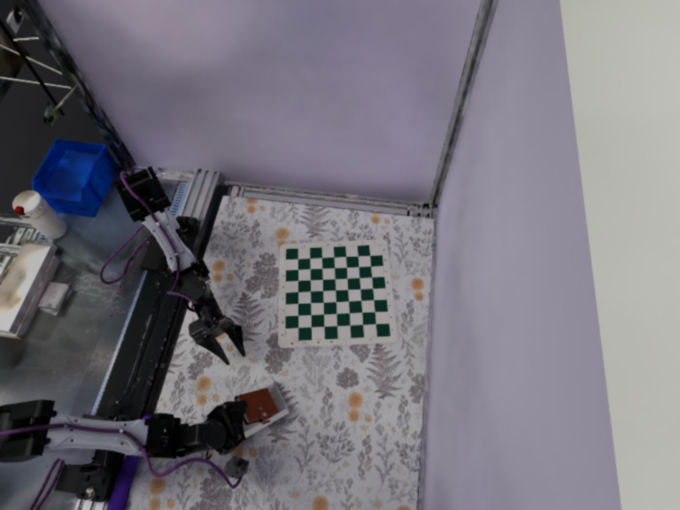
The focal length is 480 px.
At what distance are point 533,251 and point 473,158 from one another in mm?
520

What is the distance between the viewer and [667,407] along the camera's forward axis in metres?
1.980

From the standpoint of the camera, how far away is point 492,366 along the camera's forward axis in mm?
677

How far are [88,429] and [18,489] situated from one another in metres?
0.525

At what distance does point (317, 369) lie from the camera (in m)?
1.310

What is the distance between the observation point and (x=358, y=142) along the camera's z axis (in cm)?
141.7

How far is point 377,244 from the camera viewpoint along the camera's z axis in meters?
1.491

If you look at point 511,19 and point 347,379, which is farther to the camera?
point 347,379

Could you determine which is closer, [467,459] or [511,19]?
[467,459]

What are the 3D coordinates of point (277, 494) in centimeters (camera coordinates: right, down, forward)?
(-15.3, 58.6, 116.6)

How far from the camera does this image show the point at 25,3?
113.4 cm

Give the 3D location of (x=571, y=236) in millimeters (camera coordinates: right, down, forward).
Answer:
(220, -17, 453)

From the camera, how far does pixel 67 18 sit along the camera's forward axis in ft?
3.845

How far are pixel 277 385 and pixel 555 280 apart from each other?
956 millimetres

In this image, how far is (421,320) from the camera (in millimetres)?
1374

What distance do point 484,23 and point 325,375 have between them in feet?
3.074

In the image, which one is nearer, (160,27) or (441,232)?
(160,27)

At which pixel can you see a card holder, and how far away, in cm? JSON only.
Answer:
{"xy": [260, 403], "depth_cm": 122.2}
